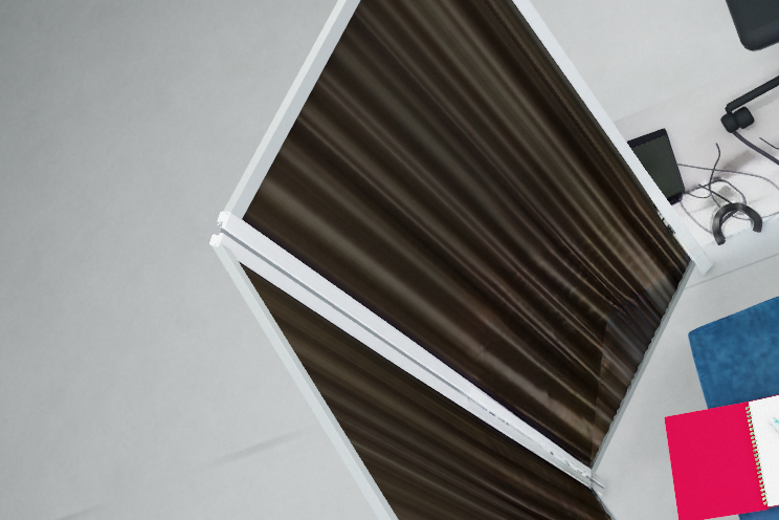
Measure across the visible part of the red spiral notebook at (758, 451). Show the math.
Actual size ~ 20.4 cm
Edges: (748, 401), (770, 507)
Apparent size = sqrt((770 - 748)**2 + (507 - 401)**2) = 108 px
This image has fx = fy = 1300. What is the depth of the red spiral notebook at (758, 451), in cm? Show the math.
Distance from the camera = focal length * actual size / apparent size = 1300 * 20.4 / 108 = 245.6 cm
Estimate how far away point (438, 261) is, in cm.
237.5
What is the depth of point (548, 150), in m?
2.57
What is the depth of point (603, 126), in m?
2.71
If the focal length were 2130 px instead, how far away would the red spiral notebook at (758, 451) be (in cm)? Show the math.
Distance from the camera = focal length * actual size / apparent size = 2130 * 20.4 / 108 = 402.3 cm
